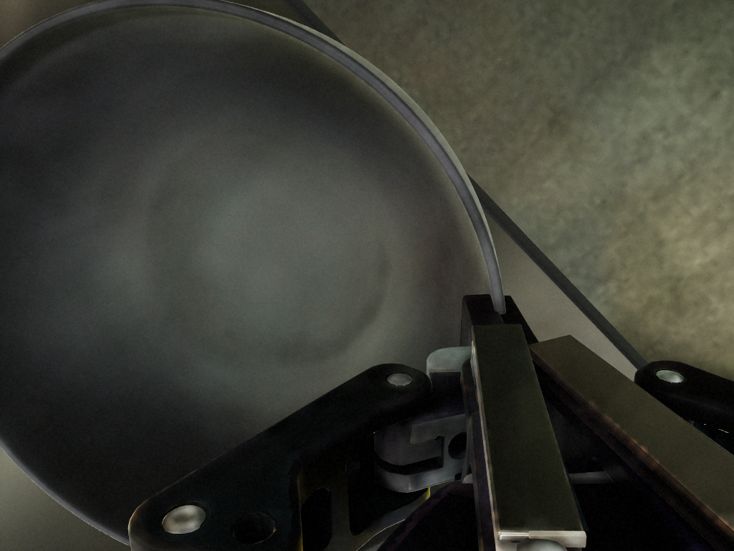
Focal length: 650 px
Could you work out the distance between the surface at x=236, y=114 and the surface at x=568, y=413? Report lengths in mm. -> 154 millimetres
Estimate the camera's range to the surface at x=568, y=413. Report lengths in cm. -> 10.8 centimetres
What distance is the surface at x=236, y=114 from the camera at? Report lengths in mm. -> 217 millimetres
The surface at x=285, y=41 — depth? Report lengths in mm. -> 172 millimetres
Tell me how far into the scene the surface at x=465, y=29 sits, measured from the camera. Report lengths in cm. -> 89.6 centimetres
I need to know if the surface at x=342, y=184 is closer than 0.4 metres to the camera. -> Yep
